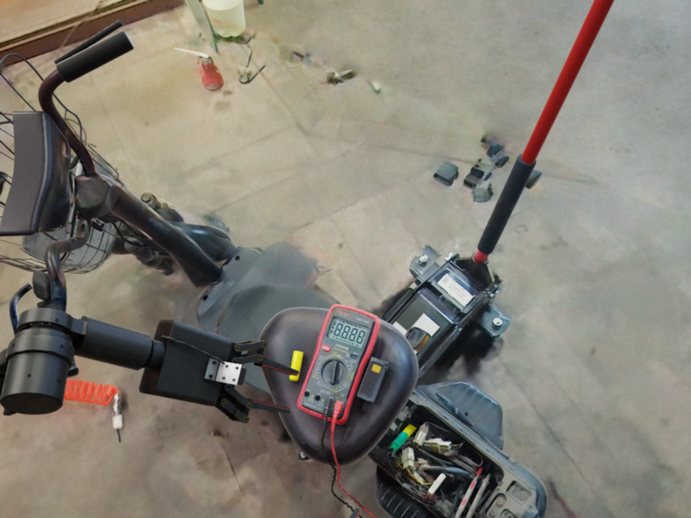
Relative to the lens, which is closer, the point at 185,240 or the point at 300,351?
the point at 300,351

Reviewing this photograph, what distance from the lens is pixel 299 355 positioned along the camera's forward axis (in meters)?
1.029

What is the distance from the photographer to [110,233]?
144.6 cm

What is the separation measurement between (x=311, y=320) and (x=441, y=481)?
0.379 m

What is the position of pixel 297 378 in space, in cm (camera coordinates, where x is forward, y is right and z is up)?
(102.2, -8.1, -20.0)

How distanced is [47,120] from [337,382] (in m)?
0.639

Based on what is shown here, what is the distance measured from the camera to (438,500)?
112.4cm

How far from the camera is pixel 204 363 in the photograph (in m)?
0.805

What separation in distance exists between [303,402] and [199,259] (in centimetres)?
65.0

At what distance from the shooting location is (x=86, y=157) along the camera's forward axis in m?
1.103

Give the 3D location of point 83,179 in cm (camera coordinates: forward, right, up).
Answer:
(110.0, -47.4, 14.4)

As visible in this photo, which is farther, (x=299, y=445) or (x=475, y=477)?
(x=475, y=477)

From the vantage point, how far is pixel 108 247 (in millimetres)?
1450

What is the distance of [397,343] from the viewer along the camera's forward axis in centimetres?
103.4

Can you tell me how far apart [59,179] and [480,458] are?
89.4cm

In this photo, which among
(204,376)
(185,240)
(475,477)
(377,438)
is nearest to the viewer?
(204,376)

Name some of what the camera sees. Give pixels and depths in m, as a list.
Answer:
- small dark grey box (372,381): 0.986 m
- scooter wiring (436,490): 1.130 m

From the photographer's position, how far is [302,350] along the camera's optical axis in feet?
3.437
